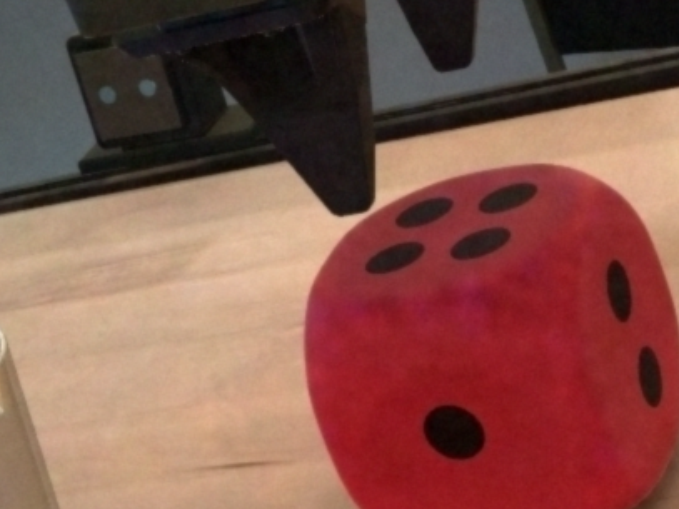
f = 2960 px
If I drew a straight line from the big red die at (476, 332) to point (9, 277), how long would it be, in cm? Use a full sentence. The distance of the big red die at (476, 332) from point (9, 277) is about 38.9 cm.
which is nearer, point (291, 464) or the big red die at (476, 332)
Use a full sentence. Between point (291, 464) and the big red die at (476, 332), the one closer to the camera is the big red die at (476, 332).
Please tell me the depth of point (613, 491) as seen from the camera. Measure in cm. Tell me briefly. The distance from the camera to point (613, 491) is 77.5 cm.
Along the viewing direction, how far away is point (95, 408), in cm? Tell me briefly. The distance from the camera to point (95, 408) is 97.9 cm.
